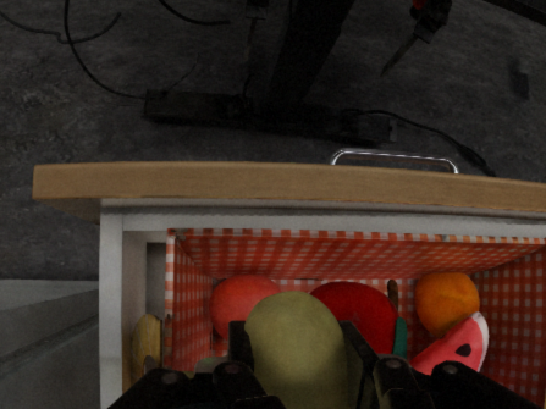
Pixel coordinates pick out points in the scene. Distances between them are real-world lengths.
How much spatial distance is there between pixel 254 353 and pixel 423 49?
1.292 m

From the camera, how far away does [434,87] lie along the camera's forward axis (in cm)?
120.3

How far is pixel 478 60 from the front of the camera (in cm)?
125.1

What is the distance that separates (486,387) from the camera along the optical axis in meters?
0.110

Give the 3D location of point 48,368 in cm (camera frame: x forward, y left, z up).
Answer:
(37.5, 22.9, -16.7)

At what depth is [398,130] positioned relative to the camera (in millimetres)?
1160

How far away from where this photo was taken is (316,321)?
0.496ft

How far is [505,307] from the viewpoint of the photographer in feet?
0.960

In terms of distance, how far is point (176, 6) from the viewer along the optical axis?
112.2cm

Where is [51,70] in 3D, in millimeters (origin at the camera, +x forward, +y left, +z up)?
(1041, 594, 390)

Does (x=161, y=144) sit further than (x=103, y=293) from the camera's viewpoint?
Yes

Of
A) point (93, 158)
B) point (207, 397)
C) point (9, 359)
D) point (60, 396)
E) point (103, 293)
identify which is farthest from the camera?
point (93, 158)

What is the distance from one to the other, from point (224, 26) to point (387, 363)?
1158 millimetres

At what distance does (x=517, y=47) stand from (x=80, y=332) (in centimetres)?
156.0

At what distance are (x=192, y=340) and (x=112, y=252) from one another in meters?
0.075

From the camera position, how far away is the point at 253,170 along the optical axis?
0.210 meters

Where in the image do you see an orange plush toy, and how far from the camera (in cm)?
(453, 300), 29.7 cm

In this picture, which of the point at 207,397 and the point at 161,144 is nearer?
the point at 207,397
